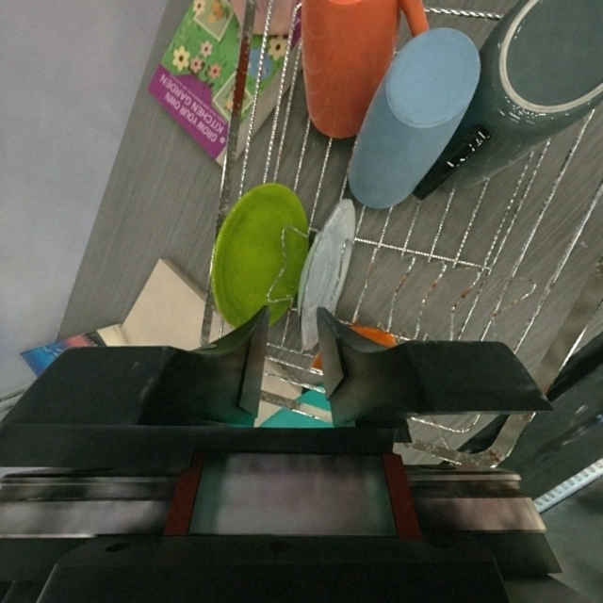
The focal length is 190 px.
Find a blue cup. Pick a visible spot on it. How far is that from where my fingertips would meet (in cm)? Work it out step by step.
Where the fingertips would meet: pixel (292, 303), depth ≈ 14.2 cm
Blue cup: pixel (397, 135), depth ≈ 12.5 cm
Forward = object depth - fingertip depth = 12.5 - 14.2 = -1.7 cm
Right of the fingertips ≈ 7.1 cm
Down from the fingertips ≈ -11.4 cm
Straight-line distance = √(forward² + right² + down²) = √((-1.7)² + 7.1² + (-11.4)²) = 13.5 cm
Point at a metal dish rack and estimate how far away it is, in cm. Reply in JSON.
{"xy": [522, 199], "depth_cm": 19.9}
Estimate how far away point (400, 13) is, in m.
0.132
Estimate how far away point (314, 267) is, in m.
0.175
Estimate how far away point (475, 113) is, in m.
0.135
